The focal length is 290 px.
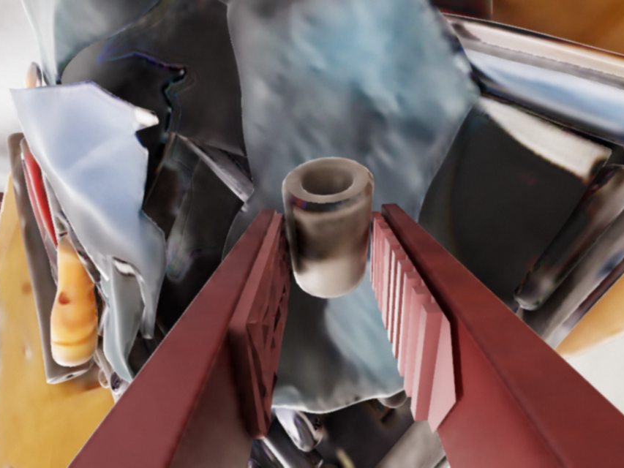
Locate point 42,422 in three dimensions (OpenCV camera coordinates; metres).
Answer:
(-0.269, 0.188, 0.301)

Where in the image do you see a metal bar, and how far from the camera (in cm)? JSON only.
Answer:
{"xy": [525, 86], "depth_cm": 11.7}

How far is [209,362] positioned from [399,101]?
0.492ft

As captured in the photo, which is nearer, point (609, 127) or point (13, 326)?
point (609, 127)

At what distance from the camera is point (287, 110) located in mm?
160

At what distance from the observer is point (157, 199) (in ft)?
0.84

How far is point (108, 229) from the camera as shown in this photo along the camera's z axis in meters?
0.21

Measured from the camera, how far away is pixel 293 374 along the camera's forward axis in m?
0.15

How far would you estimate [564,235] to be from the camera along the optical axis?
109mm

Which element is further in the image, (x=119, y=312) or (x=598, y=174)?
(x=119, y=312)

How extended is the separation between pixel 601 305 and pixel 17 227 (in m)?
0.61

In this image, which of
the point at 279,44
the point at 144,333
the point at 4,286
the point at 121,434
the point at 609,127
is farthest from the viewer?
the point at 4,286

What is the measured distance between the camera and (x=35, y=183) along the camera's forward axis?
12.04 inches

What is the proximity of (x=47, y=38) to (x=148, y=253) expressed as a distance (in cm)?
14.3

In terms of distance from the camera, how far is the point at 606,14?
0.13 meters

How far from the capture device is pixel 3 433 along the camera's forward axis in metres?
0.31

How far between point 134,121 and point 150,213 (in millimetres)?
138

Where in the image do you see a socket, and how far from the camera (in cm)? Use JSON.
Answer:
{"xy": [339, 266], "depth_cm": 7.3}

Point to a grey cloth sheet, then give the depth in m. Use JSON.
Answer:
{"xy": [58, 136], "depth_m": 0.160}

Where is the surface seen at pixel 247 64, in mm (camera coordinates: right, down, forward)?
(-34, -90, 155)
